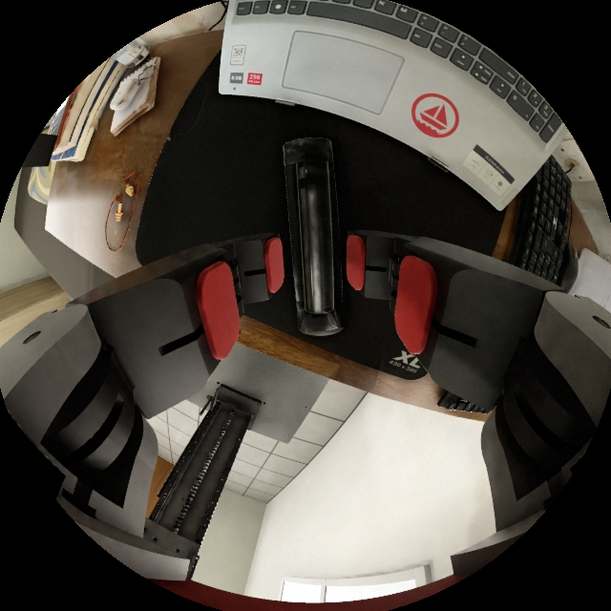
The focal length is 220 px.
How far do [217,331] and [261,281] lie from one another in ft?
0.20

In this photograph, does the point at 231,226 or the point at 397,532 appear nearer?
the point at 231,226

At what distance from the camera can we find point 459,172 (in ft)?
0.52

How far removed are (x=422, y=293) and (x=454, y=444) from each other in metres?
0.66

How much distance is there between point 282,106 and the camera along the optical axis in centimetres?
16.5

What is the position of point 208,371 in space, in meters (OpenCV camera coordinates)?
(-0.033, 0.023, 0.067)

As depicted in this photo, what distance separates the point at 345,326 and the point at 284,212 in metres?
0.14

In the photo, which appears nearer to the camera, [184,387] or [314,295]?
[184,387]

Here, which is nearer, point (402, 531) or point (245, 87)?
point (245, 87)

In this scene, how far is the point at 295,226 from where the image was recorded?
0.650ft

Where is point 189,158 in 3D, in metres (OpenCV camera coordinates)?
(-0.136, -0.174, 0.190)

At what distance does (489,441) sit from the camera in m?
0.03

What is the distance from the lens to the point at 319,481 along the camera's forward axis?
109.6 centimetres

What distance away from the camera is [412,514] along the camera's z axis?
0.39 meters

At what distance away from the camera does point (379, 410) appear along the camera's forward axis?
94.1cm

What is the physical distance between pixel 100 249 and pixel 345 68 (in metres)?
0.42

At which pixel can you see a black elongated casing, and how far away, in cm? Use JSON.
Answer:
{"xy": [317, 273], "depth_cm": 19.1}

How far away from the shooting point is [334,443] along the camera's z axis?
1.22 metres
